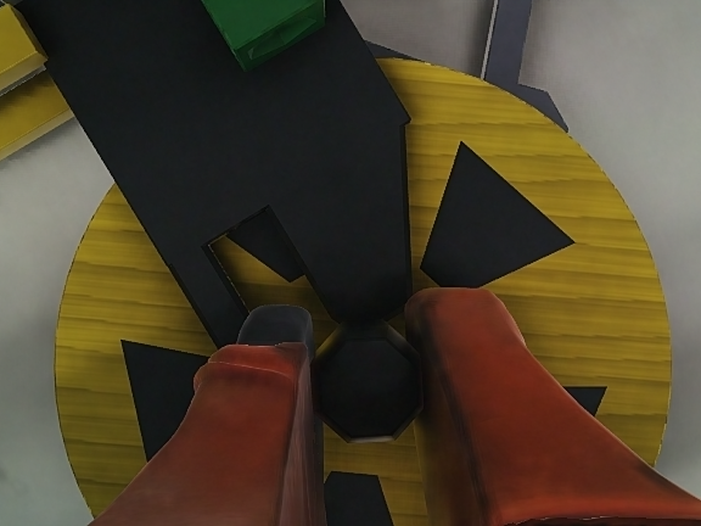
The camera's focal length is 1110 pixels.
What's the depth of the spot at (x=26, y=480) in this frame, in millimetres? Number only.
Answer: 205
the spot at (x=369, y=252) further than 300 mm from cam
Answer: No
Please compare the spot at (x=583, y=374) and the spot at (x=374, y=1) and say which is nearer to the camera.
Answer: spot at (x=583, y=374)
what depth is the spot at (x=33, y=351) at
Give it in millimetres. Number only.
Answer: 205
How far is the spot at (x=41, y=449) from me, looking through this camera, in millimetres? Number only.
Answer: 205
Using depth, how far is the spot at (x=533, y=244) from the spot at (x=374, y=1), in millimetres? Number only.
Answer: 81
